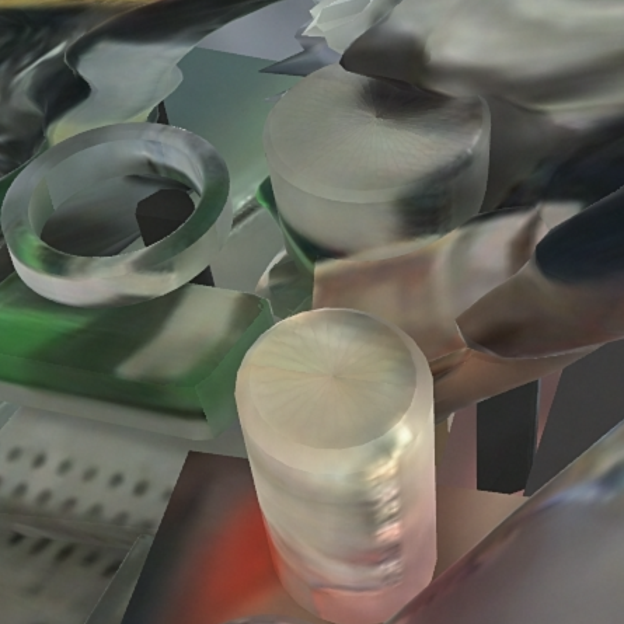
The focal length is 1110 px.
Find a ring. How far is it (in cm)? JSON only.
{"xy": [58, 274], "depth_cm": 38.5}
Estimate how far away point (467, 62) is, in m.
0.393
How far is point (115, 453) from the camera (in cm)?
41.8
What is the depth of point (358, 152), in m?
0.385
